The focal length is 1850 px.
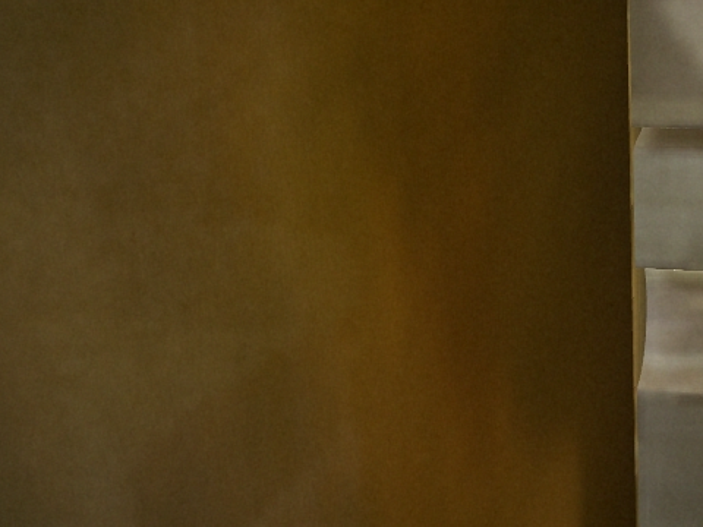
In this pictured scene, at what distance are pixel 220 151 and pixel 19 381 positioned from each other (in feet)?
0.276

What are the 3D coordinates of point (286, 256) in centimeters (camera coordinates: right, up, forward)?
(-1.3, 0.1, 37.2)

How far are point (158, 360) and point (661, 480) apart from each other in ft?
0.287

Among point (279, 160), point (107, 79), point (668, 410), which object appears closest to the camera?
point (107, 79)

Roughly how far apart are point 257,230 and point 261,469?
4.7cm

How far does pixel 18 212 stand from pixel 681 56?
0.102 m

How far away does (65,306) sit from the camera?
276 mm

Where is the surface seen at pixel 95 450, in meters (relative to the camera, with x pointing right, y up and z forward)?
(-0.040, -0.029, 0.289)

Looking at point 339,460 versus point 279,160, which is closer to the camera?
point 279,160

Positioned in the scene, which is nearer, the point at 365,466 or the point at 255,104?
the point at 255,104

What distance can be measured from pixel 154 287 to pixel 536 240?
0.320 meters

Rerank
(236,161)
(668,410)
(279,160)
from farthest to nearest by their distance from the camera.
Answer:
(279,160) → (236,161) → (668,410)

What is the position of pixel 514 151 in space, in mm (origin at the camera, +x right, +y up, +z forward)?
(51, 35, 573)

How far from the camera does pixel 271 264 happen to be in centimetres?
36.4

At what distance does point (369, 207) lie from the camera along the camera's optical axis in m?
0.426

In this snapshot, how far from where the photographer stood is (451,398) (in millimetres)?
510

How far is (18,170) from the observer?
0.855ft

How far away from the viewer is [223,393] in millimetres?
341

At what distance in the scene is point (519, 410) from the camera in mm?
599

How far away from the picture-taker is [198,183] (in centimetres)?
32.5

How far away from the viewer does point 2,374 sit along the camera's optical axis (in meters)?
0.258

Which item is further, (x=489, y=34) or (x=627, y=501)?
(x=627, y=501)

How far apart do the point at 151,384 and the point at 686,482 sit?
0.301 feet
